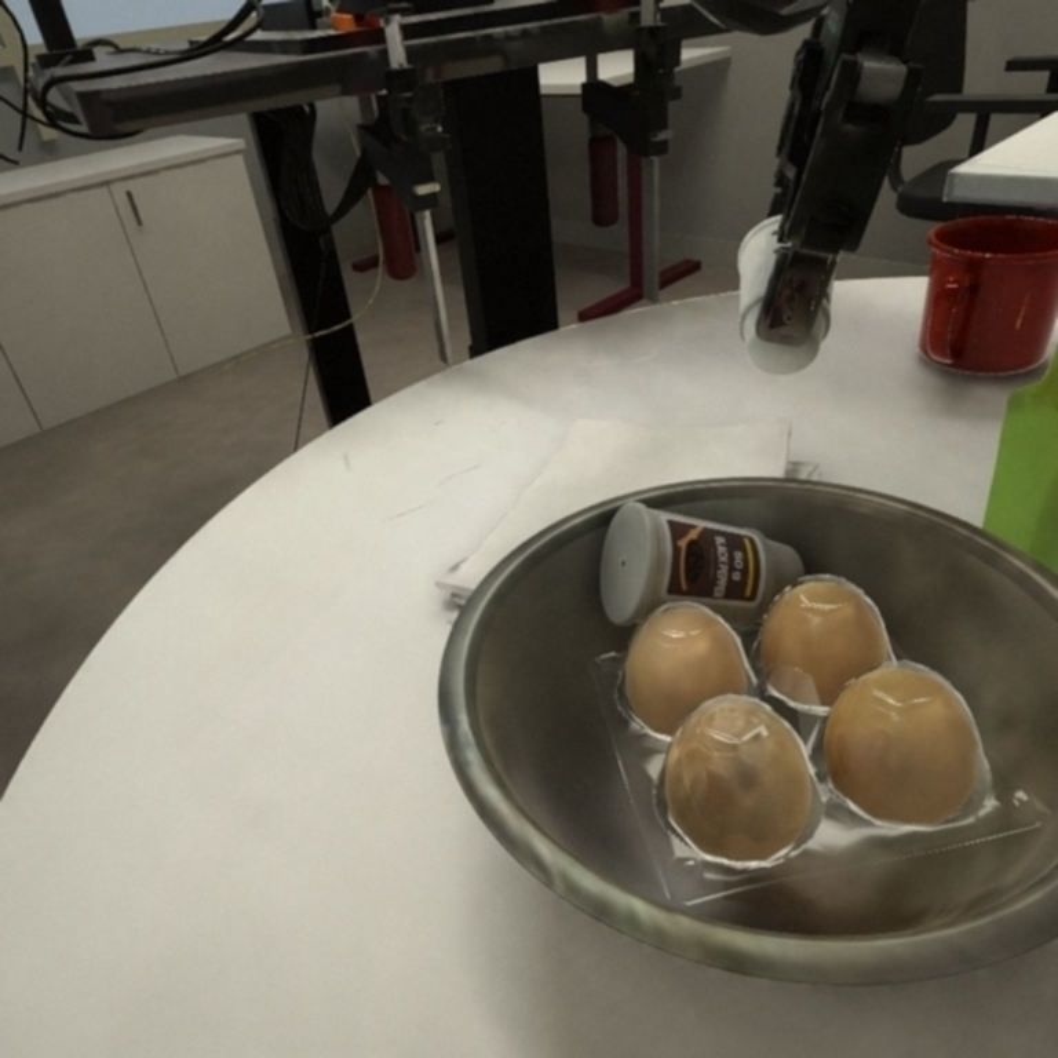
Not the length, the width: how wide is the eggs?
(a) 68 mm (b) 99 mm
b
